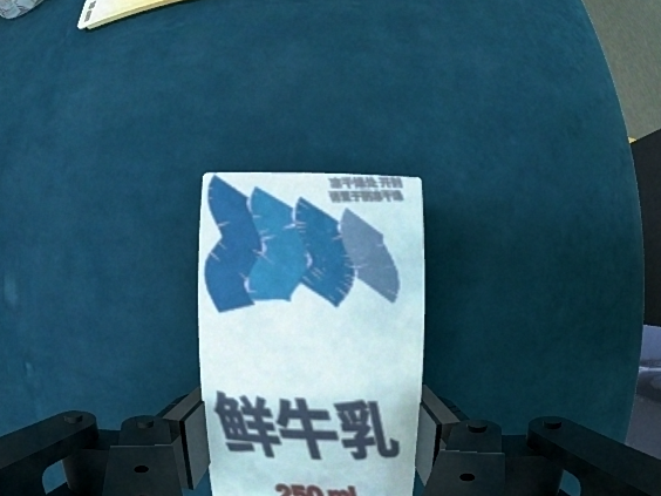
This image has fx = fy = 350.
Next, the distance between the point at <359, 430> and the point at <501, 168>.
[a] 48.5 centimetres
[b] 12.3 centimetres
[c] 24.4 centimetres

b

Next, the distance between the point at <600, 386> and the point at <271, 362>.
[a] 16.9 centimetres
[b] 5.6 centimetres
[c] 9.7 centimetres
[d] 3.2 centimetres

a

Next, the distance between the point at <458, 398> and the point at <253, 22>.
[a] 10.5 centimetres
[b] 20.0 centimetres

b

camera to the point at <600, 386> distance pls
[a] 62.5 centimetres
[b] 134.2 centimetres
[c] 13.5 centimetres
[d] 29.1 centimetres

c

How far does the camera sit from the point at <359, 430>?
[a] 9.3 centimetres
[b] 4.3 centimetres
[c] 19.7 centimetres

a

Determine whether the point at <253, 22> or the point at <271, 362> is closer to the camera.
[a] the point at <253, 22>
[b] the point at <271, 362>

b

